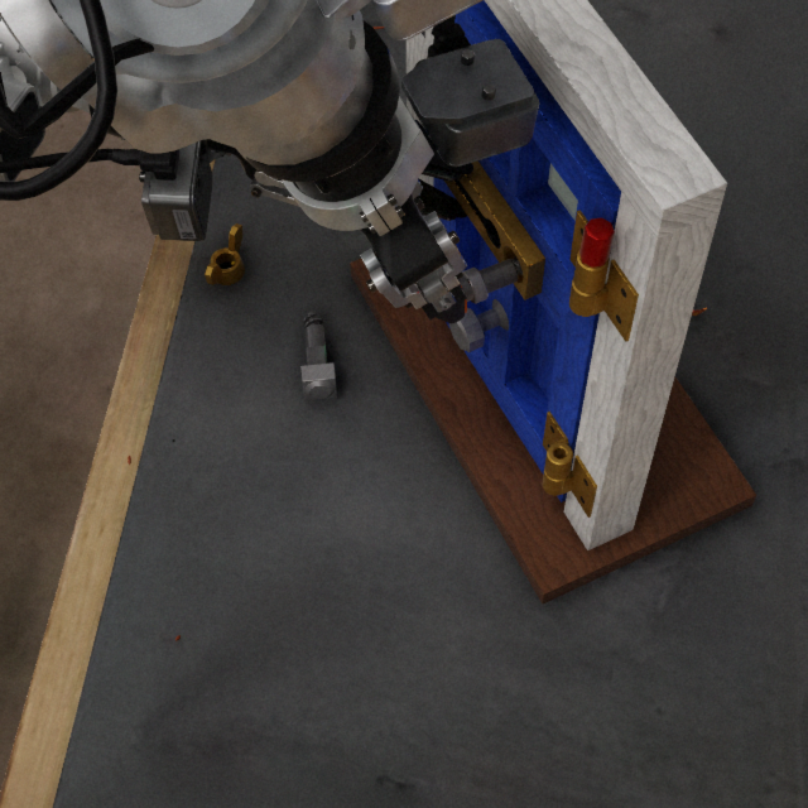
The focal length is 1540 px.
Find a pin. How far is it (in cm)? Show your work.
Position in the image: (596, 250)
Endpoints: (592, 267), (602, 217)
Size in the image = √((602 - 592)² + (267 - 217)²) = 51 px
Physical size ≈ 2.3 cm
Depth = focal length × physical size / size in the image = 1540 × 2.3 / 51 = 69.5 cm
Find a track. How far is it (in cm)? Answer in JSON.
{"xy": [505, 243], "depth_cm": 75.7}
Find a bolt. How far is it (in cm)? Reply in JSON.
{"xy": [322, 385], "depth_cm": 92.6}
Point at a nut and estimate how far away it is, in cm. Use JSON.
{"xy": [229, 254], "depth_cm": 98.6}
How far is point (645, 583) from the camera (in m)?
0.88
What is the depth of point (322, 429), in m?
0.93
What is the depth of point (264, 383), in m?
0.95
